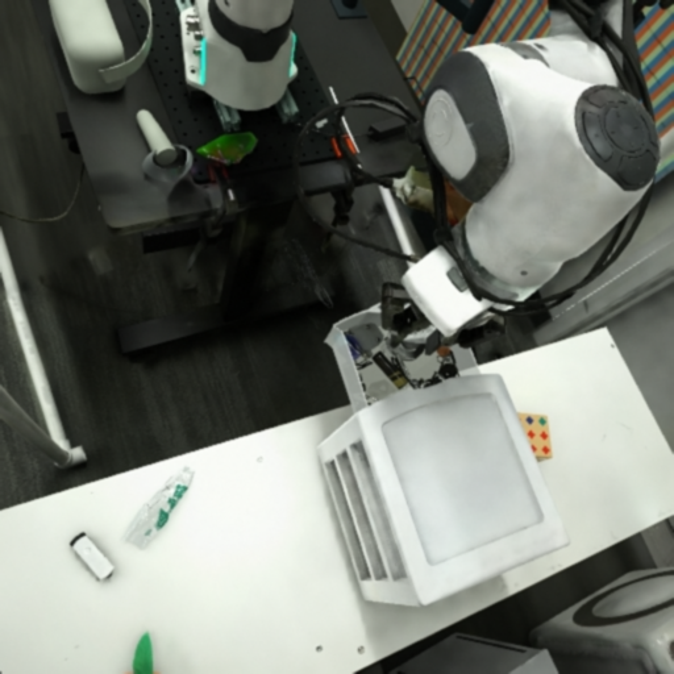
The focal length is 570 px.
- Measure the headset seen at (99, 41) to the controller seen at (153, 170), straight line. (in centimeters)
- 19.6 cm
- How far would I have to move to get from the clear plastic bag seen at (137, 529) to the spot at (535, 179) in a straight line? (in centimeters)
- 54.0 cm
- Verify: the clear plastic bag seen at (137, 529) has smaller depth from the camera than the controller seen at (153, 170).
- yes
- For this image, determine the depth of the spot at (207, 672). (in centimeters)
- 61.2 cm
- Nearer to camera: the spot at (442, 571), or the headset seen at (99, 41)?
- the spot at (442, 571)
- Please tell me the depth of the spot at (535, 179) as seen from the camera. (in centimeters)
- 38.0 cm
